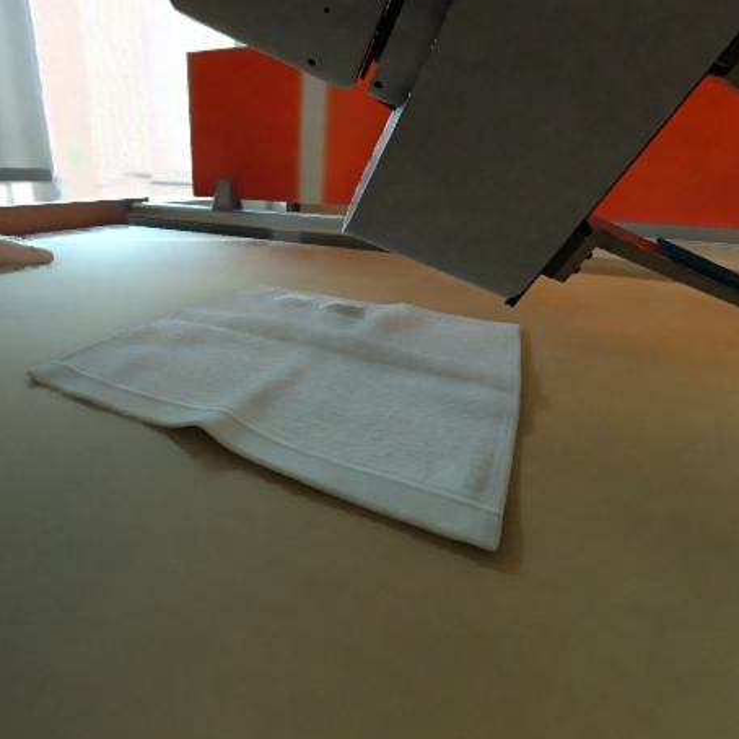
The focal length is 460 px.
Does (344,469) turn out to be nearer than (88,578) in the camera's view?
No

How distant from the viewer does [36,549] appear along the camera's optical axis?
6.54 inches

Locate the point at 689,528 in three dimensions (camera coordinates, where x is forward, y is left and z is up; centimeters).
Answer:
(22.5, -12.9, -6.2)

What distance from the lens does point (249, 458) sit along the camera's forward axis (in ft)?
0.739

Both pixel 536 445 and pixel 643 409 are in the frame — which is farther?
pixel 643 409

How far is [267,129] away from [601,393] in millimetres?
822

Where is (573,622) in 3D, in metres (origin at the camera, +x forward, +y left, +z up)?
(0.174, -0.063, -0.080)

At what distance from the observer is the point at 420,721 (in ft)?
0.455

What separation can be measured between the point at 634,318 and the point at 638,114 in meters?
0.400

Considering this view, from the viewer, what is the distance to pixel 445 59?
153 mm

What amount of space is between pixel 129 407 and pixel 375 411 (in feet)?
0.478

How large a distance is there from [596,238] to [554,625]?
147 mm

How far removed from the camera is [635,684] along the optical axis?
6.24 inches

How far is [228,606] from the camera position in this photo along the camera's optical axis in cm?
15.9

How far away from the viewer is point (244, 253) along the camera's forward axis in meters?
0.737

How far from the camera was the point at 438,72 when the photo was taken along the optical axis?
0.156 metres

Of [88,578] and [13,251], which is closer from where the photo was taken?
[88,578]
